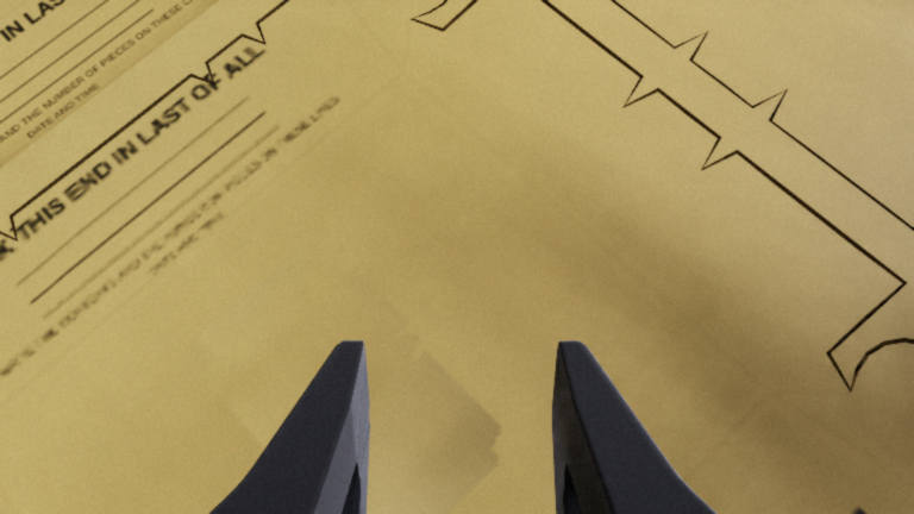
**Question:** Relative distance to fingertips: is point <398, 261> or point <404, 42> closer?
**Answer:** point <398, 261>

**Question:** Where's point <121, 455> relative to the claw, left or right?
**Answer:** left

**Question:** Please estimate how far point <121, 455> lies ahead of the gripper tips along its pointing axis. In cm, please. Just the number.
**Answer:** 6.9

